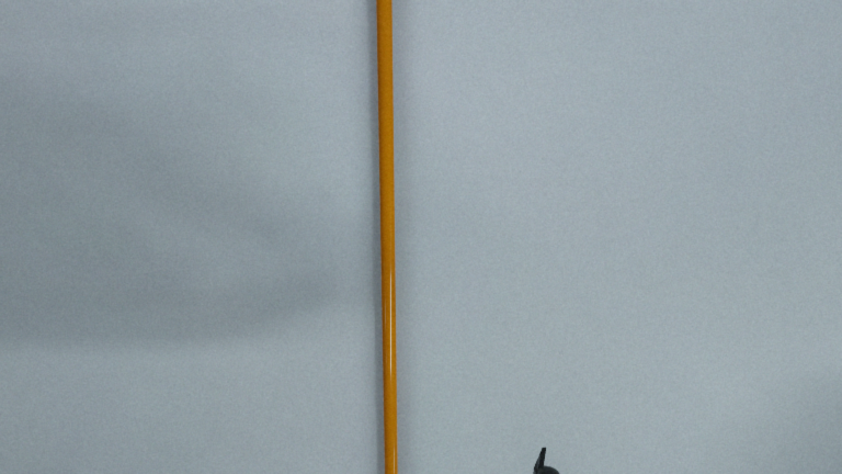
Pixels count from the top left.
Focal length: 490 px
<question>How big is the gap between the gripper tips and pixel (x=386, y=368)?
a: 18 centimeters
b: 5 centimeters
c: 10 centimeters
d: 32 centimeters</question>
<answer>b</answer>
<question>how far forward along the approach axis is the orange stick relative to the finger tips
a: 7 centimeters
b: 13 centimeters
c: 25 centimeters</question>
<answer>a</answer>
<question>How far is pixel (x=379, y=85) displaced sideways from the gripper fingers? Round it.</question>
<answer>left by 1 centimeter</answer>
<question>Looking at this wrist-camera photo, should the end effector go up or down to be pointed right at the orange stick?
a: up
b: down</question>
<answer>a</answer>
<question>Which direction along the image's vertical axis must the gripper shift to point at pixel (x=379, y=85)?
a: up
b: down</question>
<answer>a</answer>
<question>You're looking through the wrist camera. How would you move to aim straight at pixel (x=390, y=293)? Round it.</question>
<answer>left by 1 centimeter, then up by 1 centimeter</answer>
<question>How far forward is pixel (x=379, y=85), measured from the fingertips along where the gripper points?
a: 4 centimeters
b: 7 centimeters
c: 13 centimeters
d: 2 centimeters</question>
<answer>b</answer>
